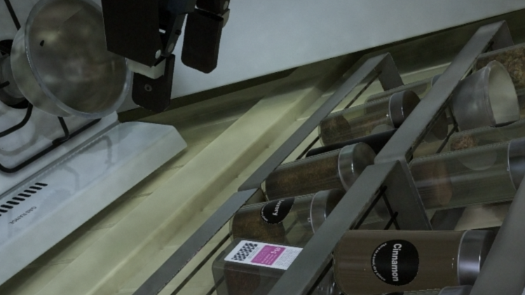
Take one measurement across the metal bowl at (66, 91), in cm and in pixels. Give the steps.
Actual size ~ 16.7 cm
Opposite edges: (36, 2), (96, 119)
Size in pixels = sqrt((96 - 36)**2 + (119 - 2)**2) = 131 px
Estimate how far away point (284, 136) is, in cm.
108.2
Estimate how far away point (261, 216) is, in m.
0.633
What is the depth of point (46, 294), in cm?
85.8
